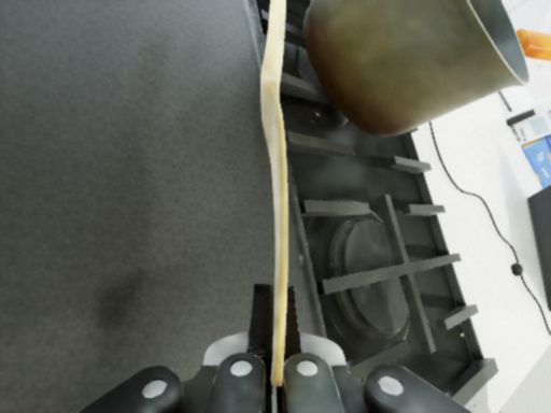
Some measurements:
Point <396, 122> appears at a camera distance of 0.31 metres.
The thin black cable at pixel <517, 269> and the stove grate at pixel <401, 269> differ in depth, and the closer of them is the stove grate.
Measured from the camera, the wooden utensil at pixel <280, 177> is 0.10 metres away.
